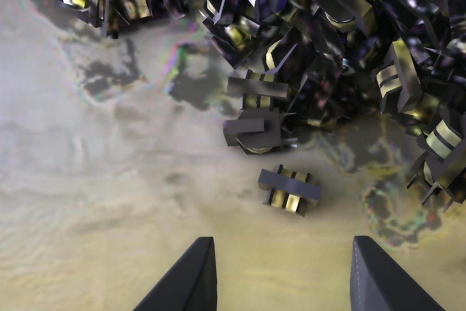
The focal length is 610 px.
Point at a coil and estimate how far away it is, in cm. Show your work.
Location: (279, 185)
Edges: (258, 179), (318, 199)
Size in the image = sqrt((318 - 258)^2 + (199 - 179)^2) = 63 px
Actual size: about 1.5 cm
Distance = focal length * actual size / size in the image = 610 * 1.5 / 63 = 14.5 cm
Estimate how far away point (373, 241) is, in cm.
10.9
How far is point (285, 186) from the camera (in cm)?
14.7
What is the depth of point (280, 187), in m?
0.147
